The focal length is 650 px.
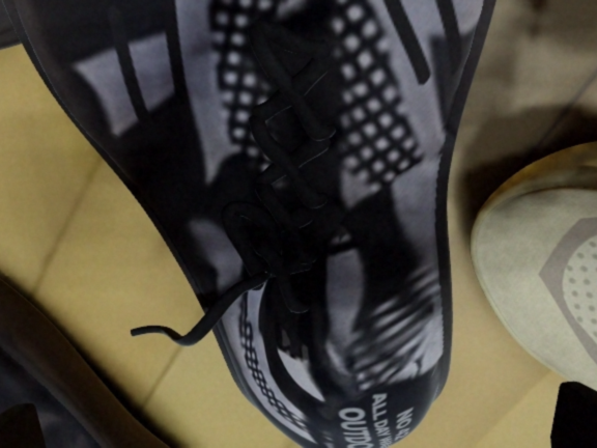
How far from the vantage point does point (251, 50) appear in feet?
0.436

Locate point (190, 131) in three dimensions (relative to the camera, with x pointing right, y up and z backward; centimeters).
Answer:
(-2.4, 2.0, -14.1)

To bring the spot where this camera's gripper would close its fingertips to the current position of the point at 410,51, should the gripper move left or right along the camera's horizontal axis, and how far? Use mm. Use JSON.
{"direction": "right", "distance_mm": 21}

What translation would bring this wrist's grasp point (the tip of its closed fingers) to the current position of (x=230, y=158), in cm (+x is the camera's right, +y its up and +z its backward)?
(-1.6, 5.0, -3.6)

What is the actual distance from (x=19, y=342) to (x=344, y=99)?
0.563 ft

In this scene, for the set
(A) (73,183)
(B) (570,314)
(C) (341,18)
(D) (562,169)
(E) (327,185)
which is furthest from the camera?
(A) (73,183)

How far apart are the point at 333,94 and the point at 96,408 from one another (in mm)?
175

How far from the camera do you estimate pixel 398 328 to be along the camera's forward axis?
0.550 feet

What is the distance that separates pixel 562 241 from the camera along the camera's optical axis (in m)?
0.188

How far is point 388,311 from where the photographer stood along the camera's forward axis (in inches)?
6.41

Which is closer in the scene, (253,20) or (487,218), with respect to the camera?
(253,20)

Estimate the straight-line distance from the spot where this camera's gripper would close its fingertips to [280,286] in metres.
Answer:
0.052

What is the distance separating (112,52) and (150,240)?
5.17 inches

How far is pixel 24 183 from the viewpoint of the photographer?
0.242 m

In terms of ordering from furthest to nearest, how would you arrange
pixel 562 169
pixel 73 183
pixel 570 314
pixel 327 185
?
1. pixel 73 183
2. pixel 570 314
3. pixel 562 169
4. pixel 327 185

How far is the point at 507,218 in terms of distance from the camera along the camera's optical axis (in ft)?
0.622

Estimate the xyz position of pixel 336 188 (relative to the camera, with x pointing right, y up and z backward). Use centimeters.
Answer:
(0.8, 0.8, -14.5)

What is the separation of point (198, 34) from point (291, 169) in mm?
36

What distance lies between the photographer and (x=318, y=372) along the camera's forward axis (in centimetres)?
17.1

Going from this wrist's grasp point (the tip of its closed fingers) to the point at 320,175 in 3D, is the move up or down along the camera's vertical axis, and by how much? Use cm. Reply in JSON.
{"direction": "up", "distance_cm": 4.5}

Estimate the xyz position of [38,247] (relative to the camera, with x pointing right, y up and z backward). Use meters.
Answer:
(-0.102, -0.009, -0.253)

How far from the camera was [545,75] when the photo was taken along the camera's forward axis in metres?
0.205

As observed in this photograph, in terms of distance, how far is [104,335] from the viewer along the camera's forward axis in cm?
26.7

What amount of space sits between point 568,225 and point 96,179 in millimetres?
162

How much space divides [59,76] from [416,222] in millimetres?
83

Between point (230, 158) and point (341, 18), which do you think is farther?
point (230, 158)

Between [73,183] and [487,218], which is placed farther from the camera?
[73,183]
